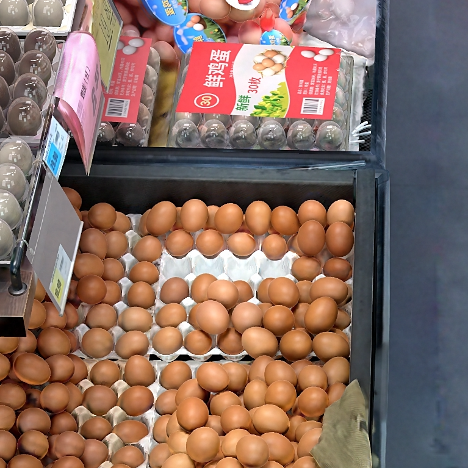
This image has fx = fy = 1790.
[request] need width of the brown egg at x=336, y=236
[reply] 4 cm
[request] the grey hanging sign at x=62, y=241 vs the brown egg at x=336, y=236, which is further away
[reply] The brown egg
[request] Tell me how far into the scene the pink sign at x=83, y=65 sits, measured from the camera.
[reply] 225 cm
